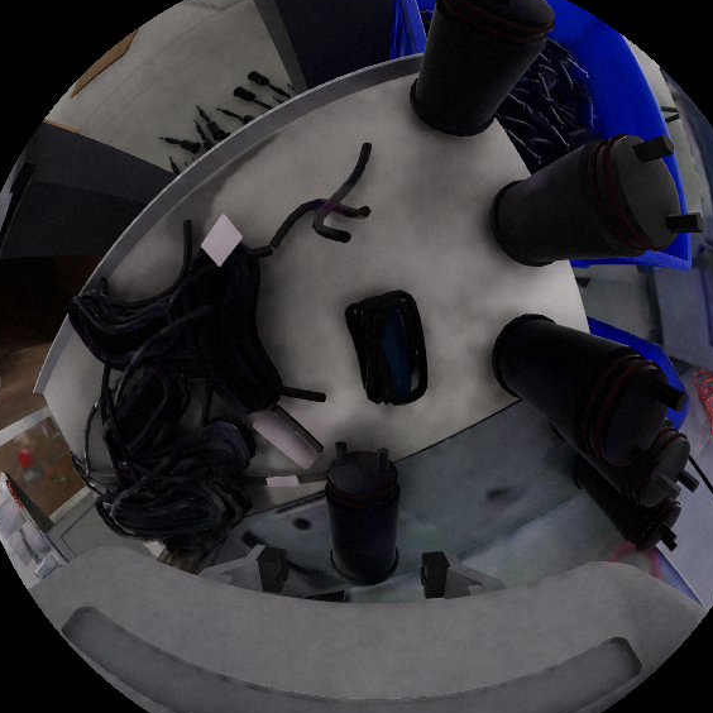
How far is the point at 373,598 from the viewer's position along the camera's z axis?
174 millimetres

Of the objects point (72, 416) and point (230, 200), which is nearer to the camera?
point (230, 200)

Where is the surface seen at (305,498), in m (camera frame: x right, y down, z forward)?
(-0.035, 0.094, 0.171)

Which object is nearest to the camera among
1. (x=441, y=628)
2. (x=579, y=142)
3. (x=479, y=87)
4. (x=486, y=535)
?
(x=441, y=628)

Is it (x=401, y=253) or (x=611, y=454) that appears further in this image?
(x=401, y=253)

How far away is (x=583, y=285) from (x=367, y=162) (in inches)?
40.26

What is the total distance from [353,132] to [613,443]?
172 mm

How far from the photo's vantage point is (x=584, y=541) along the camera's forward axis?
4.76 inches

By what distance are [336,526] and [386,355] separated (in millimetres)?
92

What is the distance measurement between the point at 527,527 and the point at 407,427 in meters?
0.139

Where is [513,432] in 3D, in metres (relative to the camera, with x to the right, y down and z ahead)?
(0.096, 0.046, 0.151)

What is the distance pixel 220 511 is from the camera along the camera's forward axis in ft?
0.472

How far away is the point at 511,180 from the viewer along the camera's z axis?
116mm

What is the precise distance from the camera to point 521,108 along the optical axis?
281 mm

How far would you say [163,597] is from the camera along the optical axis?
0.049 m

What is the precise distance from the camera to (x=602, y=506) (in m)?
0.111

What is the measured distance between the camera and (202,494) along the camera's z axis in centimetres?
14.3
